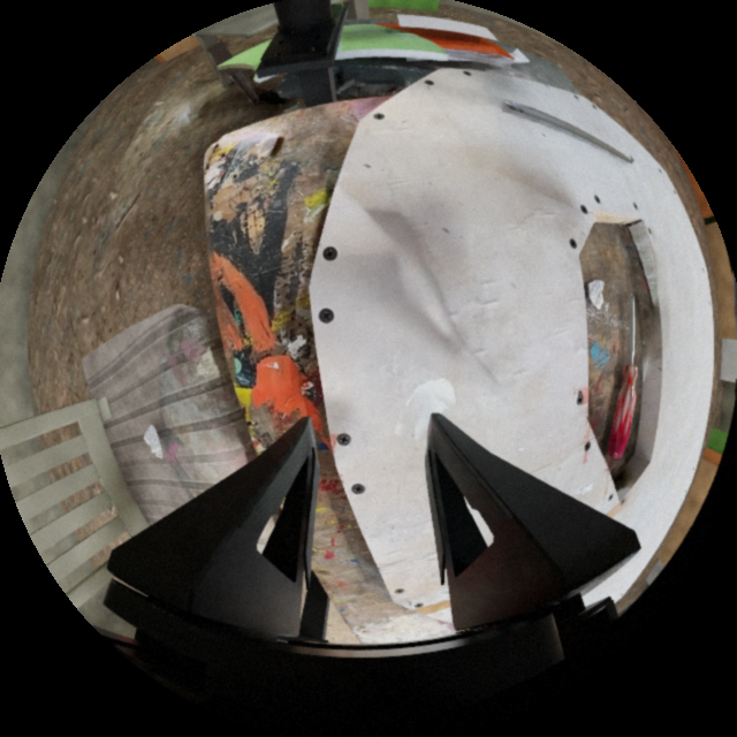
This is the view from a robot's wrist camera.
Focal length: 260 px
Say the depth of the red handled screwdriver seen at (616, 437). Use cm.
About 17.1 centimeters.
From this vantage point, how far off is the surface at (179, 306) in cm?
About 26.5 centimeters.
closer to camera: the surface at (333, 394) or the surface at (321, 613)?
The surface at (333, 394).
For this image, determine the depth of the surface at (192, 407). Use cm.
About 27.5 centimeters.
